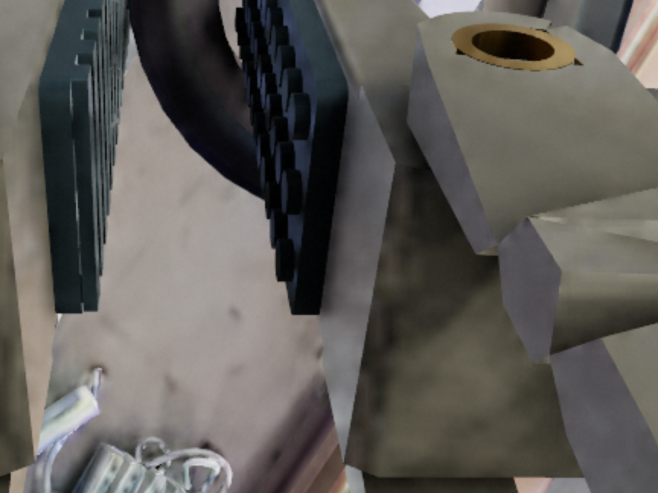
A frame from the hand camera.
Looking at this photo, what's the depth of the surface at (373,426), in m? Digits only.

0.053

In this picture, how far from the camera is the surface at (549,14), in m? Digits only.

0.102

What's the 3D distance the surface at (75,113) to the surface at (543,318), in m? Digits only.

0.033

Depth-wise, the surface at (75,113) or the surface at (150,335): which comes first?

surface at (75,113)

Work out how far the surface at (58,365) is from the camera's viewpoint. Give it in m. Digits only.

0.214

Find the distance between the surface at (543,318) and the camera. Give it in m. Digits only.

0.030

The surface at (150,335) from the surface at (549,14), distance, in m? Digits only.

0.158

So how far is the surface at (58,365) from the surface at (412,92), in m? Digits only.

0.189

